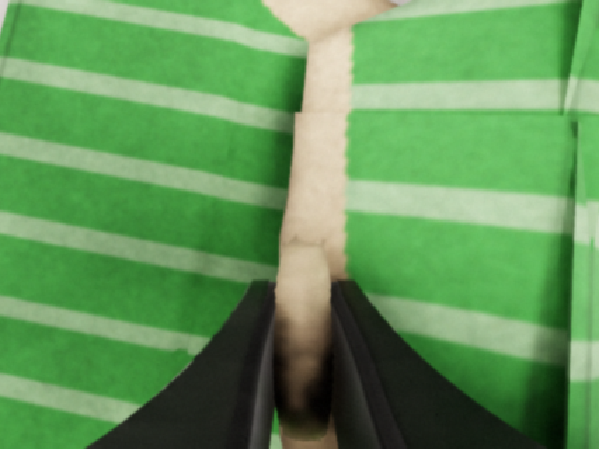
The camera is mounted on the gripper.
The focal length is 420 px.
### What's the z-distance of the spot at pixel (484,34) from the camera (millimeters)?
Approximately 101mm

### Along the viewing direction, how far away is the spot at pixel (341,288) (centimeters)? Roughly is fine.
Approximately 9cm

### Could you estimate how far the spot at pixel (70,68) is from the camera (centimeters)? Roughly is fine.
Approximately 14cm

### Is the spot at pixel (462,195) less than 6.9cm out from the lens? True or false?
False

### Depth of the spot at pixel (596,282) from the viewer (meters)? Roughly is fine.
Approximately 0.09m

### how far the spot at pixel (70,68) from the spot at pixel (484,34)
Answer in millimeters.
Approximately 128mm

